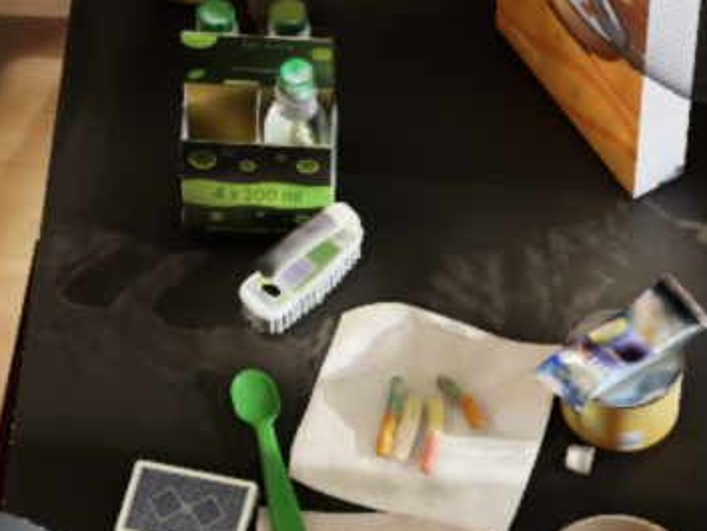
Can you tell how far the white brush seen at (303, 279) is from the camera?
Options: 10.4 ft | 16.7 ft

10.4 ft

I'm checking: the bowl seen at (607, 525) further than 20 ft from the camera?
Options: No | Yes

No

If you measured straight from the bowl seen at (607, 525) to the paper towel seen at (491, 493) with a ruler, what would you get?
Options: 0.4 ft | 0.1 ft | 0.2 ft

0.4 ft

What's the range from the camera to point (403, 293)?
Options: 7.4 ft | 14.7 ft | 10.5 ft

10.5 ft

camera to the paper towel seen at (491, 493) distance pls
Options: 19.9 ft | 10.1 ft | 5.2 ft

10.1 ft

